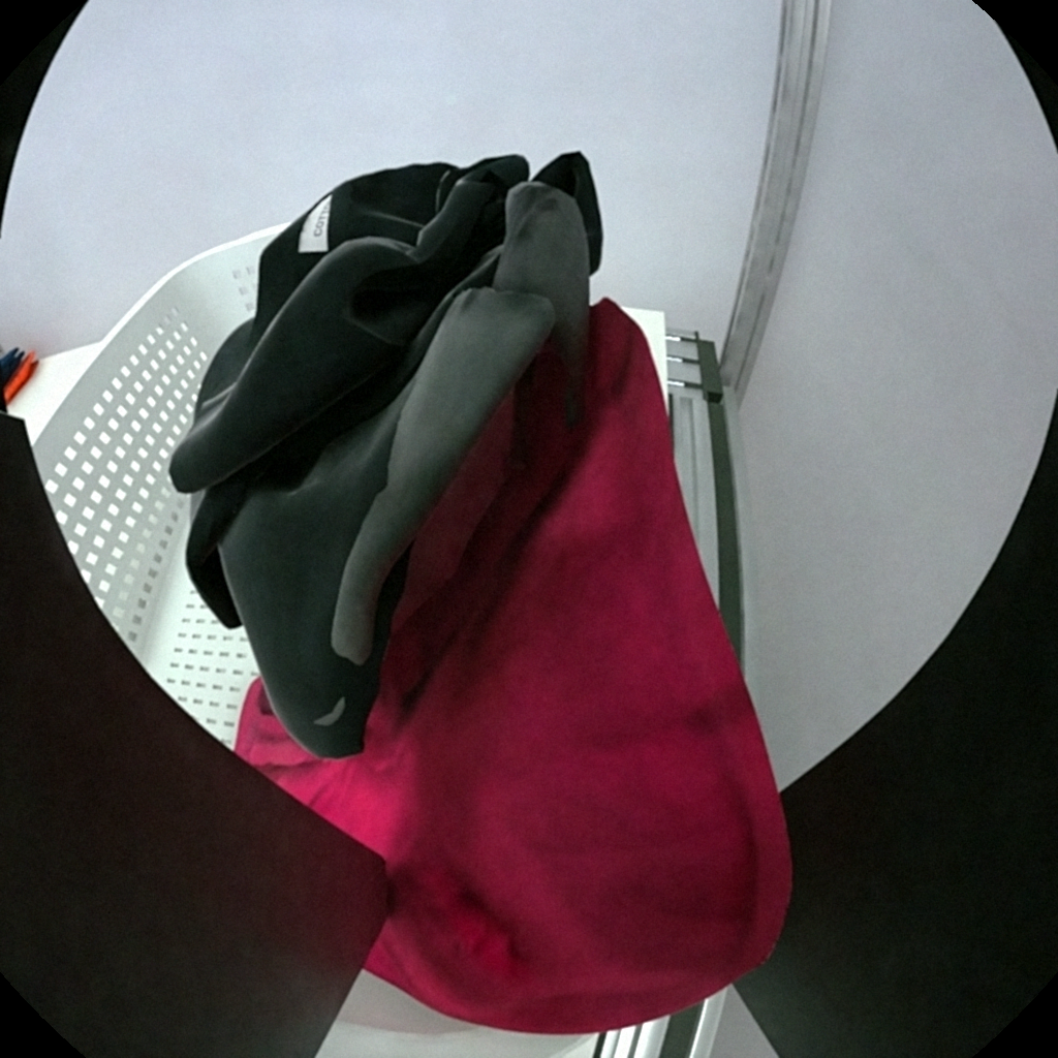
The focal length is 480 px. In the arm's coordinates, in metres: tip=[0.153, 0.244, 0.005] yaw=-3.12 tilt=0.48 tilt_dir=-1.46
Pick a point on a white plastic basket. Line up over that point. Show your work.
White plastic basket: at (214, 286)
Spot straight below the gripper: (539, 852)
Offset right in the picture ≈ -0.219 m
Offset up in the picture ≈ 0.284 m
Picture right, in the arm's axes = (cos(yaw), sin(yaw)) = (cos(-3.12), sin(-3.12)) = (-1.000, -0.022)
Picture up, in the arm's axes = (-sin(yaw), cos(yaw)) = (0.022, -1.000)
Move = offset right × picture right + offset up × picture up = -0.219 × (-1.000, -0.022) + 0.284 × (0.022, -1.000) = (0.225, -0.279) m
Goal = tip + move = (0.153, 0.244) + (0.225, -0.279) = (0.378, -0.035) m
Distance to move = √(0.225² + (-0.279)²) = 0.358 m
Lined up before moving (within 0.02 m)? 0.358 ≥ 0.02, so no
